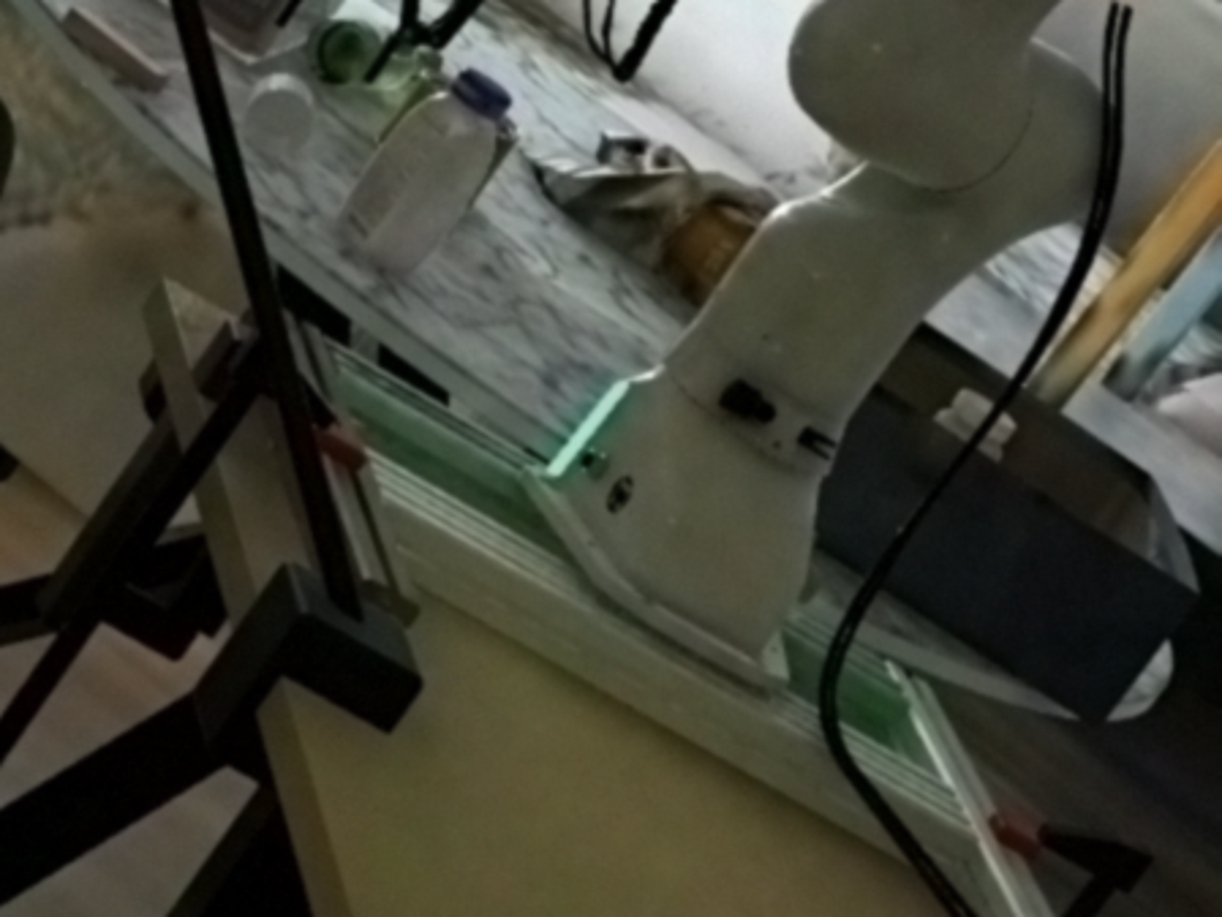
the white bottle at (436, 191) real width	0.07 meters
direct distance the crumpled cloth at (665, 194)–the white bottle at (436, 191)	0.50 meters
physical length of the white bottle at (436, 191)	0.12 meters
